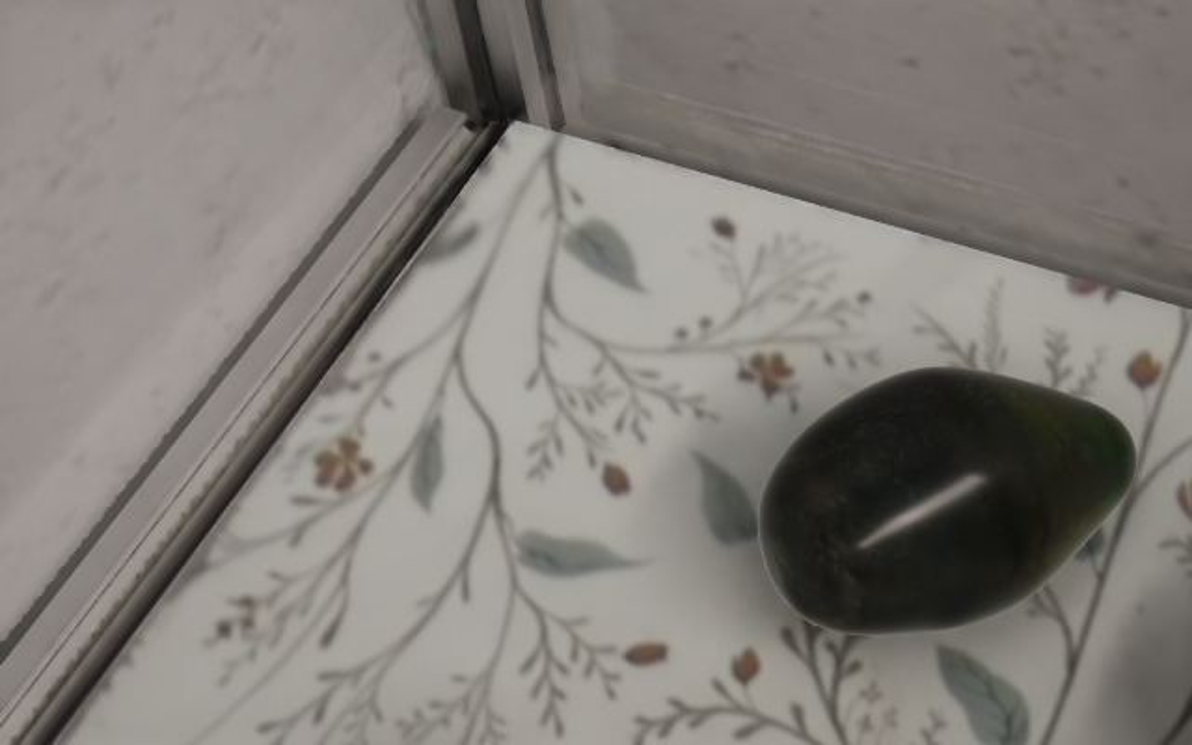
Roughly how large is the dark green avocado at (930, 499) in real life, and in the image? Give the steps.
True size: about 8.9 cm
Endpoints: (760, 542), (1136, 448)
Size in pixels = sqrt((1136 - 760)^2 + (542 - 448)^2) = 388 px
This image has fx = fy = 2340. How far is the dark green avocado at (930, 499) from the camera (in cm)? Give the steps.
Depth = focal length * true size / size in pixels = 2340 * 8.9 / 388 = 53.7 cm
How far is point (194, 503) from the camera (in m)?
0.622
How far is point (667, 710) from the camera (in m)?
0.533
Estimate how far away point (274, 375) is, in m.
0.644
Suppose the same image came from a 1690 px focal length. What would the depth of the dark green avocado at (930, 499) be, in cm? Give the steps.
Depth = focal length * true size / size in pixels = 1690 * 8.9 / 388 = 38.8 cm
